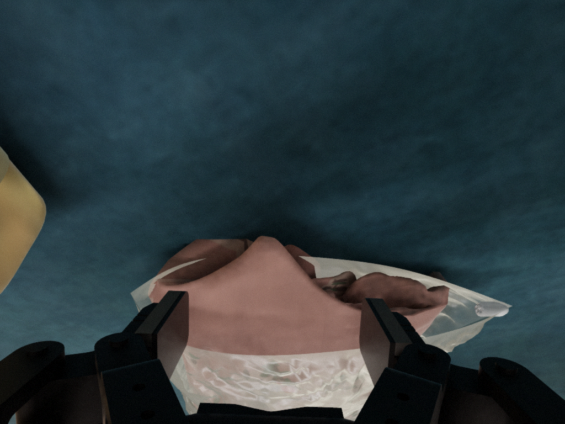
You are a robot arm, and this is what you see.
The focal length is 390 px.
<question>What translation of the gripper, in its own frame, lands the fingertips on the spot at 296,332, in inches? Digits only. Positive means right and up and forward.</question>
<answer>0.4, -0.7, 0.9</answer>
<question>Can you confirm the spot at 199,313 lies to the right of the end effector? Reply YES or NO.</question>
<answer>NO</answer>
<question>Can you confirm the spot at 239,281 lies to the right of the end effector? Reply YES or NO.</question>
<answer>NO</answer>
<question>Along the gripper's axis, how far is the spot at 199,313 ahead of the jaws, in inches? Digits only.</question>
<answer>0.9</answer>
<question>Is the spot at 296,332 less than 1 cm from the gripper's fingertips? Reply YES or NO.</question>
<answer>NO</answer>
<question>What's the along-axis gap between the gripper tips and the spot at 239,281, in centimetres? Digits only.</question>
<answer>2.0</answer>
